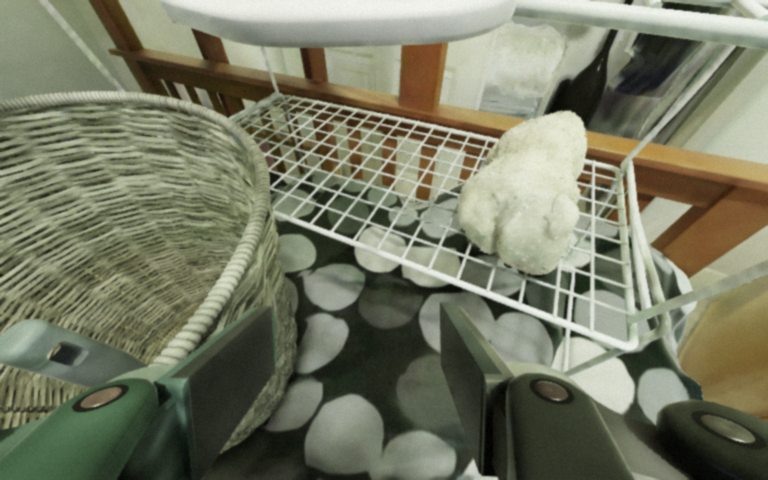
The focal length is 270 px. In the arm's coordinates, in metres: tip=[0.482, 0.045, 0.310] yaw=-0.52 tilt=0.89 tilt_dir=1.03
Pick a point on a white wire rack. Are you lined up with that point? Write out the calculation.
White wire rack: pixel (626, 265)
Spot straight below the gripper: (371, 440)
Error right in the image ≈ 0.235 m
Error up in the image ≈ 0.113 m
Image right, in the arm's axes = (cos(yaw), sin(yaw)) = (cos(-0.52), sin(-0.52)) = (0.868, -0.497)
Image up, in the arm's axes = (-sin(yaw), cos(yaw)) = (0.497, 0.868)
Move = error right * image right + error up * image up = 0.235 * (0.868, -0.497) + 0.113 * (0.497, 0.868) = (0.260, -0.019) m
Target = tip + move = (0.482, 0.045) + (0.260, -0.019) = (0.742, 0.026) m
Length of the move = sqrt(0.260^2 + (-0.019)^2) = 0.261 m
Lined up (within 0.02 m)? 0.261 >= 0.02, so no
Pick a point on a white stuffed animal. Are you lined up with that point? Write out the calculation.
White stuffed animal: pixel (526, 158)
Spot straight below the gripper: (371, 440)
Error right in the image ≈ 0.129 m
Error up in the image ≈ 0.164 m
Image right, in the arm's axes = (cos(yaw), sin(yaw)) = (cos(-0.52), sin(-0.52)) = (0.868, -0.497)
Image up, in the arm's axes = (-sin(yaw), cos(yaw)) = (0.497, 0.868)
Move = error right * image right + error up * image up = 0.129 * (0.868, -0.497) + 0.164 * (0.497, 0.868) = (0.193, 0.078) m
Target = tip + move = (0.482, 0.045) + (0.193, 0.078) = (0.675, 0.123) m
Length of the move = sqrt(0.193^2 + 0.078^2) = 0.208 m
Lined up (within 0.02 m)? 0.208 >= 0.02, so no
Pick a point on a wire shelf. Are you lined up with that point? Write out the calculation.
Wire shelf: pixel (654, 19)
Spot straight below the gripper: (371, 440)
Error right in the image ≈ 0.091 m
Error up in the image ≈ 0.068 m
Image right, in the arm's axes = (cos(yaw), sin(yaw)) = (cos(-0.52), sin(-0.52)) = (0.868, -0.497)
Image up, in the arm's axes = (-sin(yaw), cos(yaw)) = (0.497, 0.868)
Move = error right * image right + error up * image up = 0.091 * (0.868, -0.497) + 0.068 * (0.497, 0.868) = (0.113, 0.014) m
Target = tip + move = (0.482, 0.045) + (0.113, 0.014) = (0.595, 0.059) m
Length of the move = sqrt(0.113^2 + 0.014^2) = 0.114 m
Lined up (within 0.02 m)? 0.114 >= 0.02, so no
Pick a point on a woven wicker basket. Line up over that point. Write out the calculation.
Woven wicker basket: pixel (226, 224)
Spot straight below the gripper: (371, 440)
Error right in the image ≈ -0.158 m
Error up in the image ≈ 0.169 m
Image right, in the arm's axes = (cos(yaw), sin(yaw)) = (cos(-0.52), sin(-0.52)) = (0.868, -0.497)
Image up, in the arm's axes = (-sin(yaw), cos(yaw)) = (0.497, 0.868)
Move = error right * image right + error up * image up = -0.158 * (0.868, -0.497) + 0.169 * (0.497, 0.868) = (-0.053, 0.225) m
Target = tip + move = (0.482, 0.045) + (-0.053, 0.225) = (0.429, 0.270) m
Length of the move = sqrt((-0.053)^2 + 0.225^2) = 0.231 m
Lined up before the move (within 0.02 m)? 0.231 >= 0.02, so no
